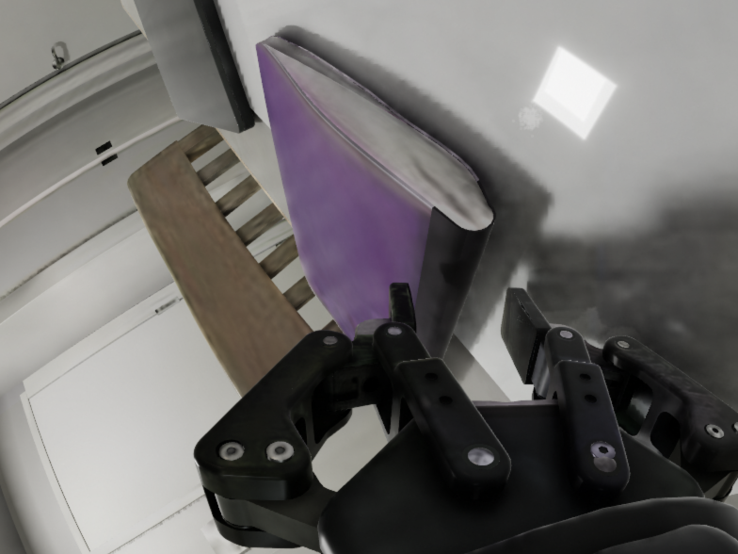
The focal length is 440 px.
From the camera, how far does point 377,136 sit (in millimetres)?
167

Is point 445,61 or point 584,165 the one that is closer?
point 584,165

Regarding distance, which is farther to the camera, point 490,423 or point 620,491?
point 490,423

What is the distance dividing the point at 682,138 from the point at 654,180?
16mm

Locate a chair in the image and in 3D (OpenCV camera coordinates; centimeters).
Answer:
[235,336], at (-14.0, 6.2, 44.7)

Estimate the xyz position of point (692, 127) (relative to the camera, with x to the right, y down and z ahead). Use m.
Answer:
(0.076, -0.037, 0.081)

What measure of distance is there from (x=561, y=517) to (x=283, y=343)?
15.02 inches

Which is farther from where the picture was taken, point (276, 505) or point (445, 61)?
point (445, 61)

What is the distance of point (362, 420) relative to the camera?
2.040 metres

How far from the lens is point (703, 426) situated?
8.1 centimetres

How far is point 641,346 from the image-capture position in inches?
4.66

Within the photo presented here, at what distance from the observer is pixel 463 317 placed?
0.733 feet

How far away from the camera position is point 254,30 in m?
0.254

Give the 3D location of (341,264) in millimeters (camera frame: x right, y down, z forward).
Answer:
(-18, -8, 293)

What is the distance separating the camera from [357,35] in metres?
0.173

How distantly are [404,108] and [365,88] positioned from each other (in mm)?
23

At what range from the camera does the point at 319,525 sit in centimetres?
7.0

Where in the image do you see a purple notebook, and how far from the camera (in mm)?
(384, 200), 170 mm

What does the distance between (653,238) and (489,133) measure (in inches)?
2.58
